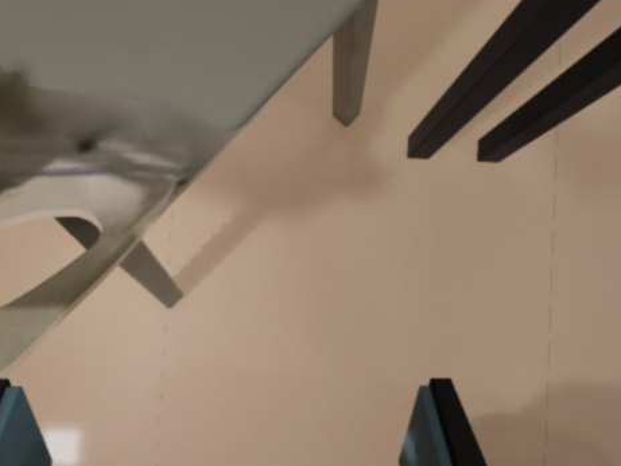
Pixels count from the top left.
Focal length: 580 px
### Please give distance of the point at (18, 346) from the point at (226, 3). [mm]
The distance of the point at (18, 346) from the point at (226, 3) is about 345 millimetres.

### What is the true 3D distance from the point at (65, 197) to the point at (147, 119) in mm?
Between the point at (65, 197) and the point at (147, 119), the distance is 101 millimetres.

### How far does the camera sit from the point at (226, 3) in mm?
The point at (226, 3) appears at a camera distance of 526 millimetres.

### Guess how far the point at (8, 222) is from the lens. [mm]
The camera is separated from the point at (8, 222) by 431 millimetres.

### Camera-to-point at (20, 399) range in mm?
The distance from the camera to the point at (20, 399) is 113 millimetres.

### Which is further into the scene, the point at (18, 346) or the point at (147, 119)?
As for the point at (18, 346) and the point at (147, 119), the farther away is the point at (147, 119).

